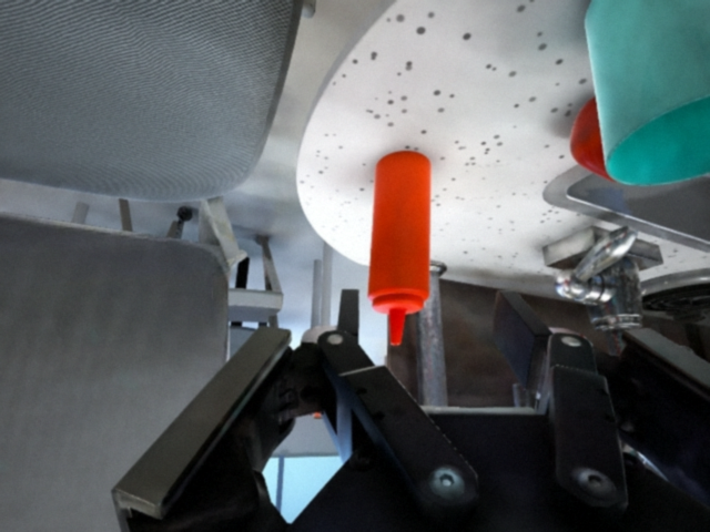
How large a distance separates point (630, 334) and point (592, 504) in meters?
0.07

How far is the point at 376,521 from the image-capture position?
2.66 inches

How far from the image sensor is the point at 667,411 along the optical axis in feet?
0.33

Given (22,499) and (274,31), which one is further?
(22,499)

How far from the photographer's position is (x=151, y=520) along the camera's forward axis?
0.07 metres

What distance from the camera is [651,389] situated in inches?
4.14

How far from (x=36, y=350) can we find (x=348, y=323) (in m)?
0.42

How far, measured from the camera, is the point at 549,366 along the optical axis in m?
0.11

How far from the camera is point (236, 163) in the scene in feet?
1.30

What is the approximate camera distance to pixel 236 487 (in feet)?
0.25

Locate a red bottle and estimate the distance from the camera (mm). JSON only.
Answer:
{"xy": [406, 226], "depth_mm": 221}

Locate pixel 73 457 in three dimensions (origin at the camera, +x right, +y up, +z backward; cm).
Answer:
(-27.9, -19.0, -40.1)

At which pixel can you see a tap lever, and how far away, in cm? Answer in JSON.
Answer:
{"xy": [567, 282], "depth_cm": 32.3}

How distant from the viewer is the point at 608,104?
13.4cm

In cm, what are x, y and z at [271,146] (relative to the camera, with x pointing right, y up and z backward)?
(-23.3, 33.2, -112.1)

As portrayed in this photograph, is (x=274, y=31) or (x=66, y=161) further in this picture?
(x=66, y=161)

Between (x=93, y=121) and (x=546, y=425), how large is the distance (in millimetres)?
404

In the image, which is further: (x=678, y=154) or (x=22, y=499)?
(x=22, y=499)

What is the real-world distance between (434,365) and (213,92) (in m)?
0.29
